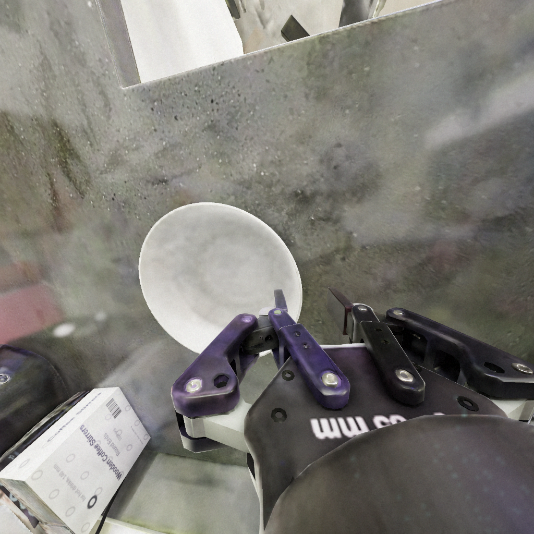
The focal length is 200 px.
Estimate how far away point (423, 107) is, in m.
0.18
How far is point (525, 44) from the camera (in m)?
0.15
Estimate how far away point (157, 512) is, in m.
0.35
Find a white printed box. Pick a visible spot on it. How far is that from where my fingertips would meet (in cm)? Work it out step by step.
Where the fingertips would meet: at (304, 298), depth ≈ 16.9 cm
White printed box: at (92, 451), depth ≈ 33.1 cm
Forward = object depth - fingertip depth = 33.1 - 16.9 = 16.2 cm
Right of the fingertips ≈ -32.1 cm
Down from the fingertips ≈ 28.0 cm
Total distance = √(forward² + right² + down²) = √(16.2² + (-32.1)² + 28.0²) = 45.6 cm
